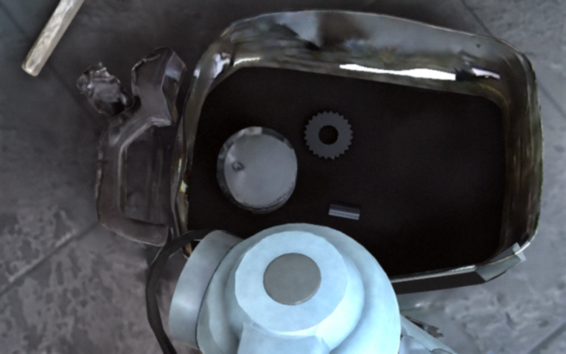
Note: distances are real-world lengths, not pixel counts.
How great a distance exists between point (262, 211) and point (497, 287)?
7.75 inches

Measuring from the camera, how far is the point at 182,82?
4.641 feet

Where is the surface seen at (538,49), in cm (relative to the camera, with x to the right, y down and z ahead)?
(20.8, -10.4, 142.5)

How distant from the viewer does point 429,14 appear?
142.9cm

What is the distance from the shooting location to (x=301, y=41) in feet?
4.469

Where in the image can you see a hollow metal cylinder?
[334,206]

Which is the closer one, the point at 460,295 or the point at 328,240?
the point at 328,240

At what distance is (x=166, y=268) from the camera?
138.8 centimetres

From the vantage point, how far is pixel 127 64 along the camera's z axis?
1.417 metres

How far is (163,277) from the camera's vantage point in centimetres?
138.6

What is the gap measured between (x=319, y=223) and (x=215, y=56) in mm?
157

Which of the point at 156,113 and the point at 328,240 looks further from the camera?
the point at 156,113

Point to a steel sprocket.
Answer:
(314,131)

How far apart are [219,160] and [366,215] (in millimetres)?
127

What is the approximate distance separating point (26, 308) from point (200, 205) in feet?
0.522

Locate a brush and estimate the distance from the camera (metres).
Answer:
(61, 11), 1.403 metres

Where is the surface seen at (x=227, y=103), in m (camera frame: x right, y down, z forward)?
(-0.044, -0.058, 1.394)

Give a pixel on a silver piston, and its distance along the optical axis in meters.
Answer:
[242, 158], 1.347 meters

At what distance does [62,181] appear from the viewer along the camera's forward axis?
1399 mm

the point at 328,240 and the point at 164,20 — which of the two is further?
the point at 164,20

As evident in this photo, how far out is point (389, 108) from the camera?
4.579ft
